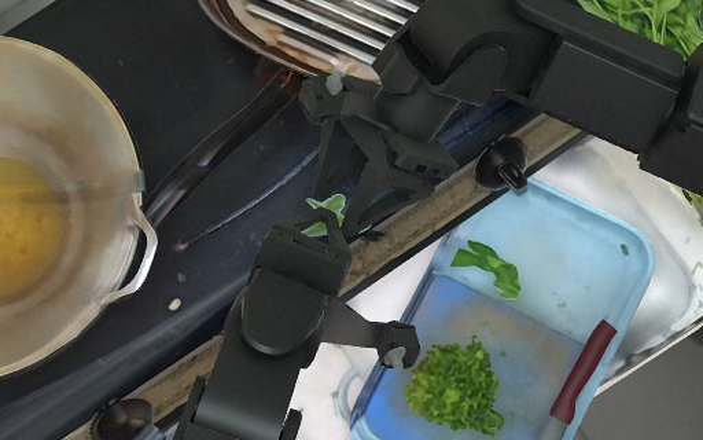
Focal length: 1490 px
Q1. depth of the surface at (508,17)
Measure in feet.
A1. 3.8 ft.

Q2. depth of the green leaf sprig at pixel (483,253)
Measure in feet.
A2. 4.7 ft.

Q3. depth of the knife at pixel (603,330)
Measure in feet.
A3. 4.5 ft.

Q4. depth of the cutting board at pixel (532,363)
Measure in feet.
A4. 4.5 ft.

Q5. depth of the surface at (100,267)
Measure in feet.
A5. 4.1 ft.

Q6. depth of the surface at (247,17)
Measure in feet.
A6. 4.4 ft.

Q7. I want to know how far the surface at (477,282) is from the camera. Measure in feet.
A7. 4.7 ft.

